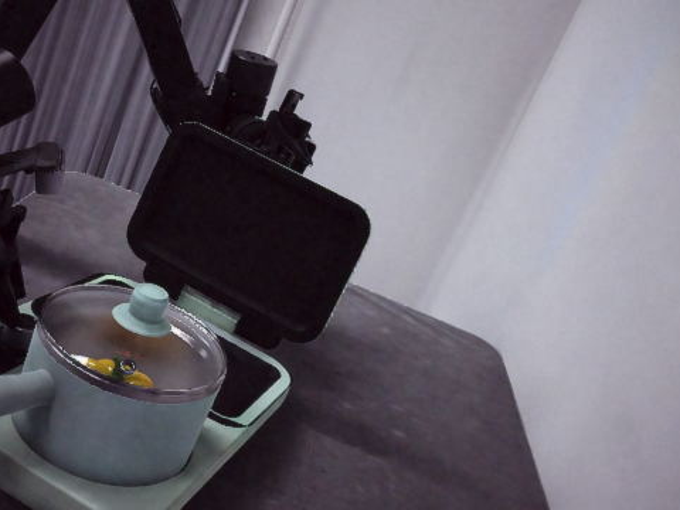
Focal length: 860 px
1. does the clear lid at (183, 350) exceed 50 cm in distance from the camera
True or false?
True.
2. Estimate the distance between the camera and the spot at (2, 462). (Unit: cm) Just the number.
65.1
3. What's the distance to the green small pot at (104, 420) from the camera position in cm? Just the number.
64.1
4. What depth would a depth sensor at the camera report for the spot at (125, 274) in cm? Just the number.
113.6
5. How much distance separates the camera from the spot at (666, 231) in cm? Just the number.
103.9
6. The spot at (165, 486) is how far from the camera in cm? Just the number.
69.0
